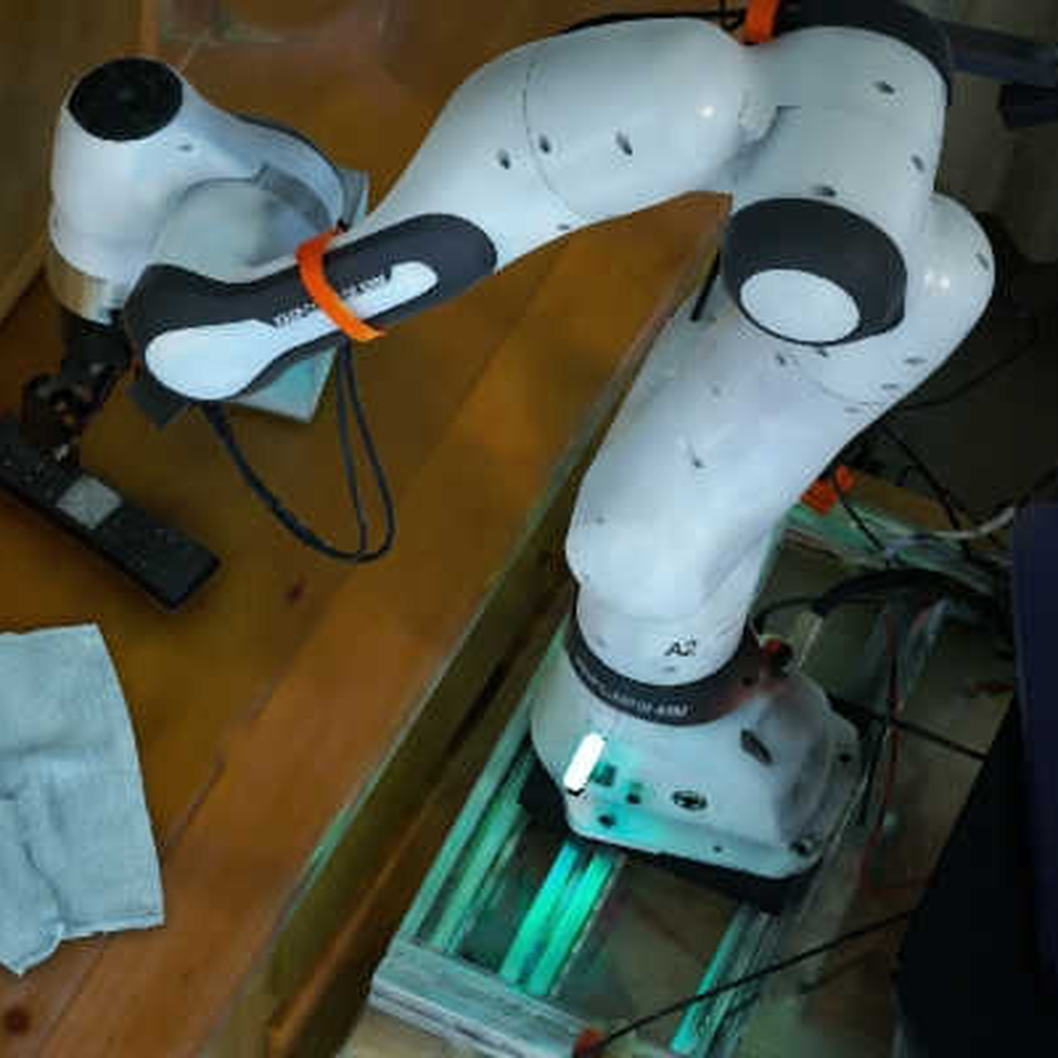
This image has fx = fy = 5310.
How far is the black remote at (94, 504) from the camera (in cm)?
364.6
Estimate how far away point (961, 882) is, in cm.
338.5
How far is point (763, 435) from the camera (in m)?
3.190
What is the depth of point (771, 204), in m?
2.974
